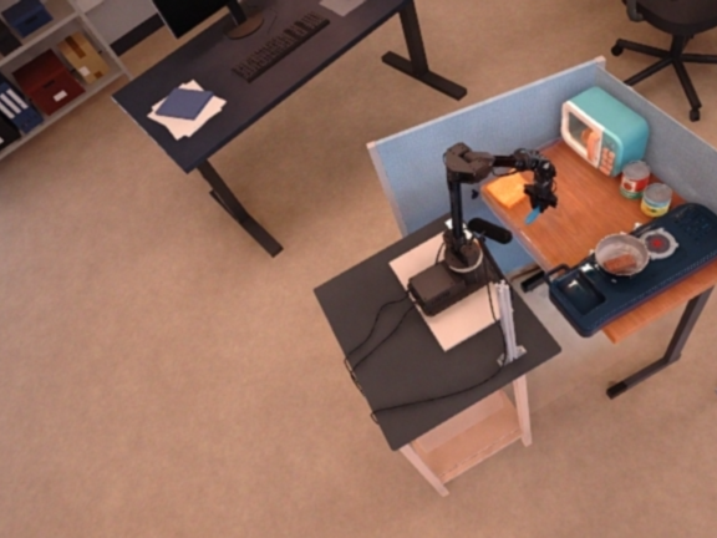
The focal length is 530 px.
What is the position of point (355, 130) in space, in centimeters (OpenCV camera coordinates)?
(-1.5, -77.2, 294.6)

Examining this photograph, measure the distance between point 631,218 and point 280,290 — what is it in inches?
62.58

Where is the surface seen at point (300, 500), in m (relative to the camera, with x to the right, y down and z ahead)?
(-0.210, 0.844, 1.952)

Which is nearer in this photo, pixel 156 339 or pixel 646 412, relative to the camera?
pixel 646 412

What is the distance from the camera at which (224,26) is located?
2.459 meters

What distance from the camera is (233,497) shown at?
6.674 ft

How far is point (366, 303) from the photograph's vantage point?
4.820 feet

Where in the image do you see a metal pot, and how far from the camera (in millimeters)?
(603,249), 1266 millimeters

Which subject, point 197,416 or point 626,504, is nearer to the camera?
point 626,504

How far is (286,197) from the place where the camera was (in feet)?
9.245

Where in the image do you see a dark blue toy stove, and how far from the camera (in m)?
(574,292), 1.282 m

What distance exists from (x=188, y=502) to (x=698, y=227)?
197.2 centimetres

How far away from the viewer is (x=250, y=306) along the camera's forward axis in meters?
2.498

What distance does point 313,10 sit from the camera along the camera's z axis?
7.668 ft

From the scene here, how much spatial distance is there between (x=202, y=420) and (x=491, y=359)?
1.439 m

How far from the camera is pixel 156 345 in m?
2.540

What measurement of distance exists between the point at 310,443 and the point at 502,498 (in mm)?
739

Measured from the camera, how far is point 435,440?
65.55 inches

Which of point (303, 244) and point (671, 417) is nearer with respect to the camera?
point (671, 417)
